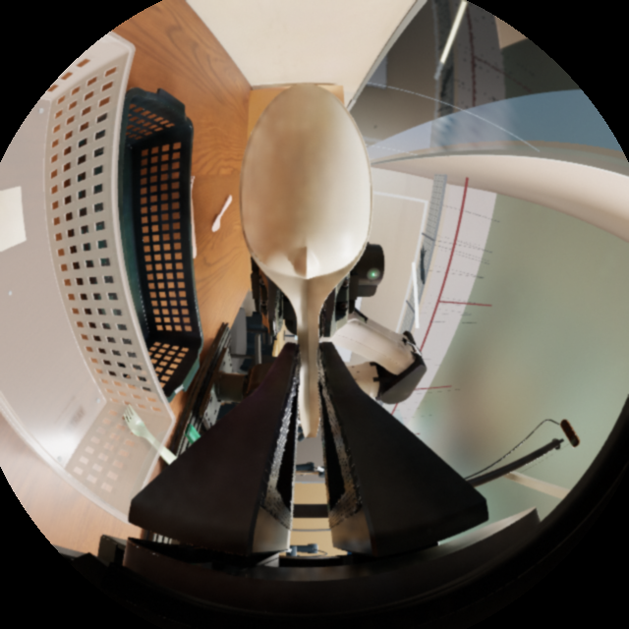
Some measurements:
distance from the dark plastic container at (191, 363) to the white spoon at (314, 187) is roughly 10.8 inches
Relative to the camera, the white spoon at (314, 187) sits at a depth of 2.0 inches.
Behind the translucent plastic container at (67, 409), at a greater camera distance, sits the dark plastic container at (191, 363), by 5.4 inches.
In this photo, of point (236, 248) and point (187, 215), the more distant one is point (236, 248).
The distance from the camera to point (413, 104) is 26.5 inches.
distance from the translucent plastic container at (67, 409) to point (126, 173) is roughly 10.3 inches
